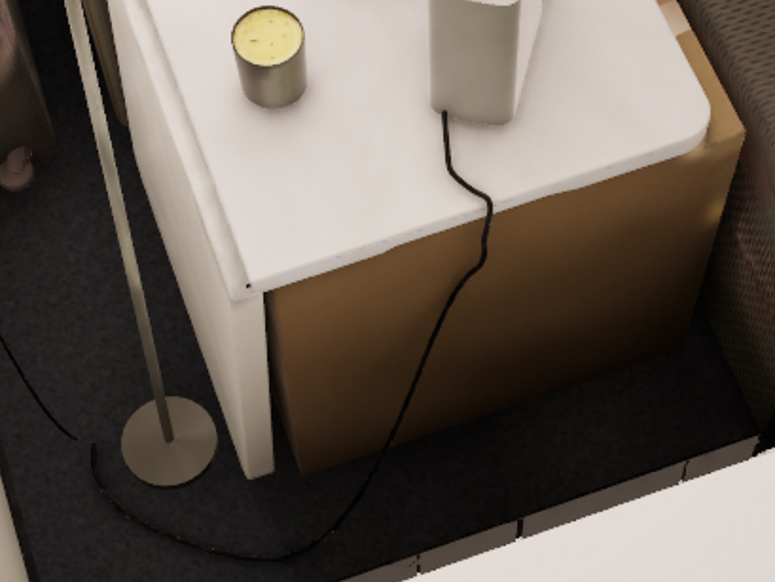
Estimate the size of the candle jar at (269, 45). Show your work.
True size ≈ 12.5 cm
Opposite edges: (269, 6), (269, 108)
Size in the image = 108 − 6 = 102 px
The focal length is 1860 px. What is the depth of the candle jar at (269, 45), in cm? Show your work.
Distance from the camera = focal length × true size ÷ size in the image = 1860 × 12.5 ÷ 102 = 227.9 cm
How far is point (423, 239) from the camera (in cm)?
225.0
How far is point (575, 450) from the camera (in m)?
2.791
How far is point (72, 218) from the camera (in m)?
2.999
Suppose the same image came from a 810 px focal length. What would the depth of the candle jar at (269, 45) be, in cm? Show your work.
Distance from the camera = focal length × true size ÷ size in the image = 810 × 12.5 ÷ 102 = 99.3 cm
